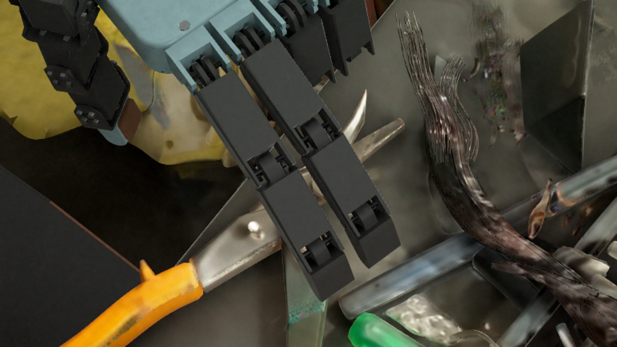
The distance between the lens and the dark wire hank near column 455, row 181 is 64 cm.
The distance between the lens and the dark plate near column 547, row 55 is 65 cm.
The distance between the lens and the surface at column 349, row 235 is 54 cm.
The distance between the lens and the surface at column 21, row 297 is 122 cm.
